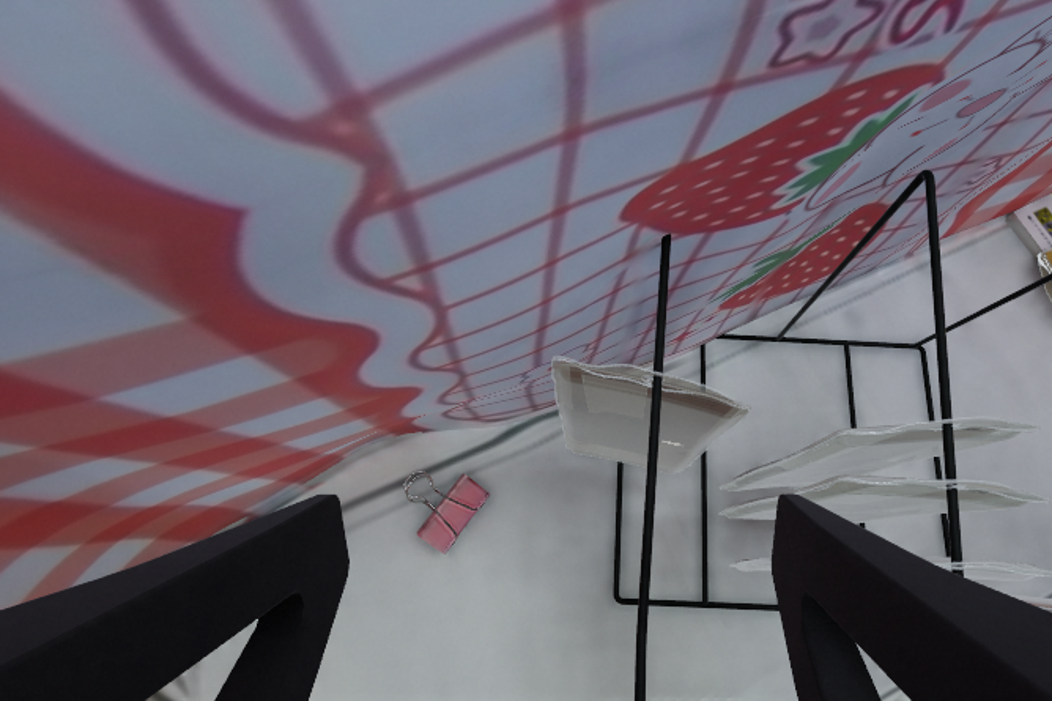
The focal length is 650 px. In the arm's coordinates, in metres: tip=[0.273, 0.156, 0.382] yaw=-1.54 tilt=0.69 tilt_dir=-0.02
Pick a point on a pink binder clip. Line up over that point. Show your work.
Pink binder clip: at (452, 511)
Spot straight below the gripper: (573, 548)
Error right in the image ≈ -0.090 m
Error up in the image ≈ 0.027 m
Image right, in the arm's axes = (cos(yaw), sin(yaw)) = (cos(-1.54), sin(-1.54)) = (0.031, -1.000)
Image up, in the arm's axes = (-sin(yaw), cos(yaw)) = (1.000, 0.031)
Move = error right × image right + error up × image up = -0.090 × (0.031, -1.000) + 0.027 × (1.000, 0.031) = (0.024, 0.091) m
New position = tip + move = (0.273, 0.156) + (0.024, 0.091) = (0.297, 0.247) m
Length of the move = √(0.024² + 0.091²) = 0.094 m
Lined up before the move (within 0.02 m)? 0.094 ≥ 0.02, so no
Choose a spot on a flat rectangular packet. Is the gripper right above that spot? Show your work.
Flat rectangular packet: at (591, 391)
Spot straight below the gripper: (573, 548)
Error right in the image ≈ 0.009 m
Error up in the image ≈ 0.064 m
Image right, in the arm's axes = (cos(yaw), sin(yaw)) = (cos(-1.54), sin(-1.54)) = (0.031, -1.000)
Image up, in the arm's axes = (-sin(yaw), cos(yaw)) = (1.000, 0.031)
Move = error right × image right + error up × image up = 0.009 × (0.031, -1.000) + 0.064 × (1.000, 0.031) = (0.064, -0.007) m
New position = tip + move = (0.273, 0.156) + (0.064, -0.007) = (0.337, 0.149) m
Length of the move = √(0.064² + (-0.007)²) = 0.064 m
Lined up (within 0.02 m)? 0.064 ≥ 0.02, so no
